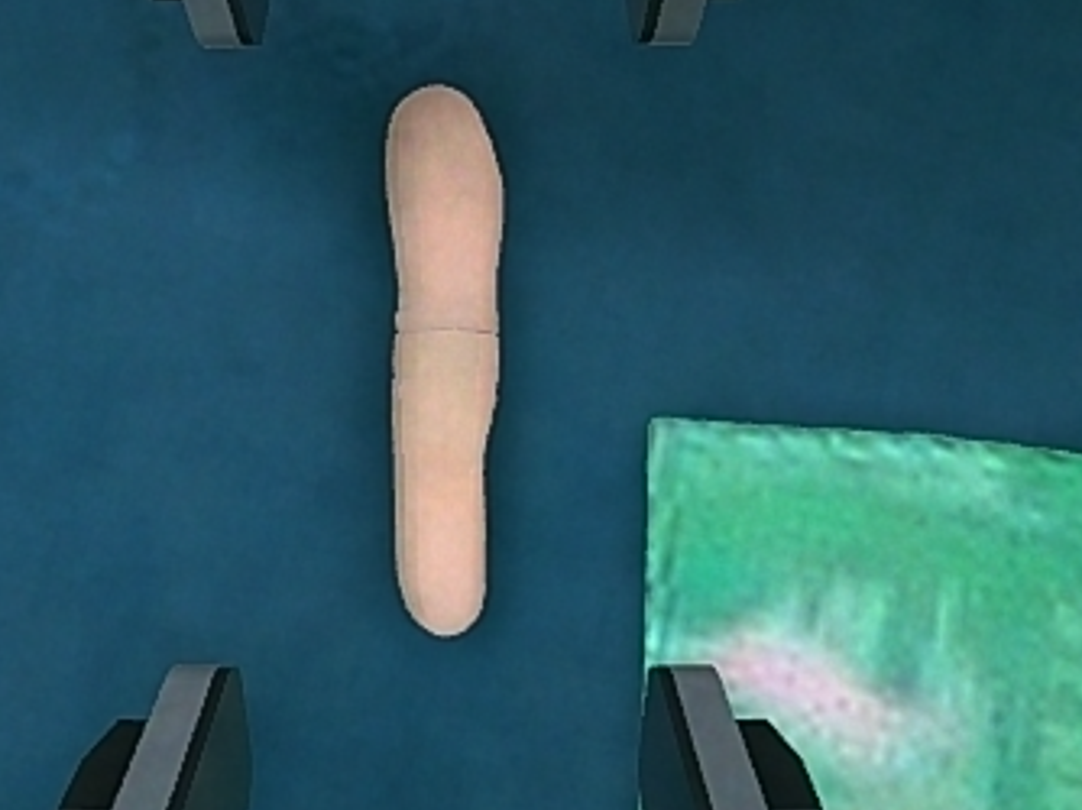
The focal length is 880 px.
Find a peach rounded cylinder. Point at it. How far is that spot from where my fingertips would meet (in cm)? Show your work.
Where the fingertips would meet: pixel (444, 752), depth ≈ 9.9 cm
Peach rounded cylinder: pixel (461, 390), depth ≈ 13.6 cm
Forward = object depth - fingertip depth = 13.6 - 9.9 = 3.7 cm
Right of the fingertips ≈ 0.2 cm
Down from the fingertips ≈ -3.6 cm
Total distance = √(forward² + right² + down²) = √(3.7² + 0.2² + (-3.6)²) = 5.2 cm
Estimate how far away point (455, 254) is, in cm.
13.8
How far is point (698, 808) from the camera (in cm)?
8.1
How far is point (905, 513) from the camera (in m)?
0.14
